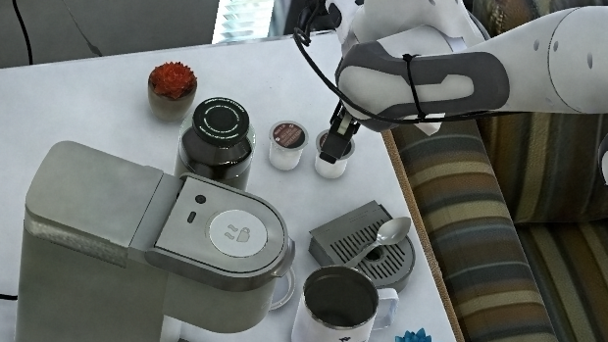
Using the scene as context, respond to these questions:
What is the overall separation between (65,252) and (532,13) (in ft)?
2.686

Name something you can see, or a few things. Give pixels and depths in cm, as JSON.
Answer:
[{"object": "red plant", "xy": [167, 96], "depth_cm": 279.0}, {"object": "gray coffee maker", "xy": [119, 240], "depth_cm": 234.4}, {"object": "white container", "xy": [333, 338], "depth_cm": 257.4}]

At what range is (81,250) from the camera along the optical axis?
2374 millimetres

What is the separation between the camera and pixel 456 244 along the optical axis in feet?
9.338

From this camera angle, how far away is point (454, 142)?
2.942 metres

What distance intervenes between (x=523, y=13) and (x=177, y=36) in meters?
0.758

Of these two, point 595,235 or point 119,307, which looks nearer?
point 119,307

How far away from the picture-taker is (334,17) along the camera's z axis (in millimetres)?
2648

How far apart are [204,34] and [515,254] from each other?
855 millimetres

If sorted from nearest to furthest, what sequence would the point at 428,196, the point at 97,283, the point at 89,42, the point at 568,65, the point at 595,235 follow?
1. the point at 568,65
2. the point at 97,283
3. the point at 428,196
4. the point at 595,235
5. the point at 89,42

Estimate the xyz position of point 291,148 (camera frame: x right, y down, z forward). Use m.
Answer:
(-0.015, -0.028, 2.774)

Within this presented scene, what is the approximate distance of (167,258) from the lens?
91.78 inches

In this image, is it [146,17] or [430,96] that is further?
[146,17]

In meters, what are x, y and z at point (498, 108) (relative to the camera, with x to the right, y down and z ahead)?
(0.201, -0.065, 2.344)

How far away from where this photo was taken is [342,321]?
2.675 meters

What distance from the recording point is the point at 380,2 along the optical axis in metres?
2.530

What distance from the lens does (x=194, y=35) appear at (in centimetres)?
351.5

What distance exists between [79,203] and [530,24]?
50.4cm
